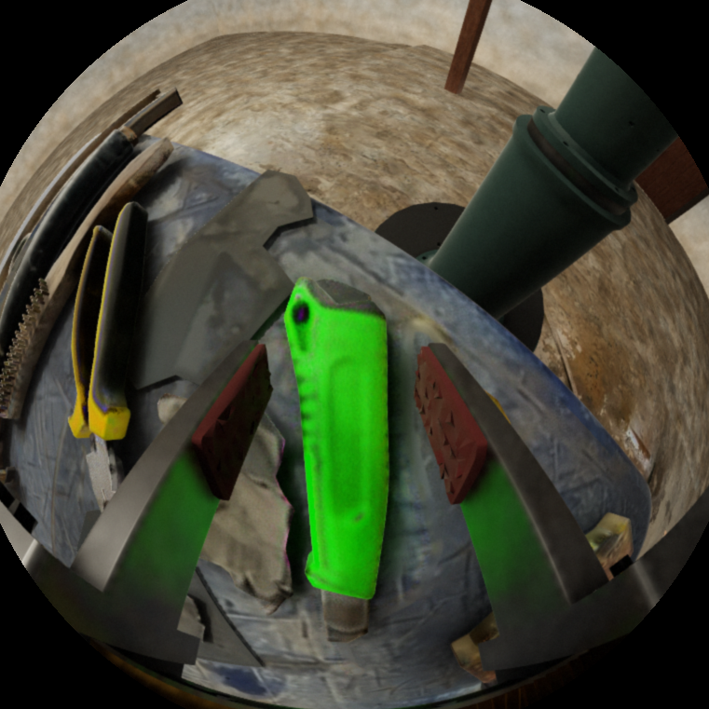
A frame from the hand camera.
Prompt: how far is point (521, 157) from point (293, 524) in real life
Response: ~32.0 centimetres

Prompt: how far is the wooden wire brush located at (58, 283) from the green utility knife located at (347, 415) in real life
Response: ~20.0 centimetres

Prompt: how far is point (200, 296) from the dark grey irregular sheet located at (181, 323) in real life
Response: ~1.5 centimetres

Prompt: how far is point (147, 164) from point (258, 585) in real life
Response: ~24.0 centimetres

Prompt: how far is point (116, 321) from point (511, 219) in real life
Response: ~32.8 centimetres

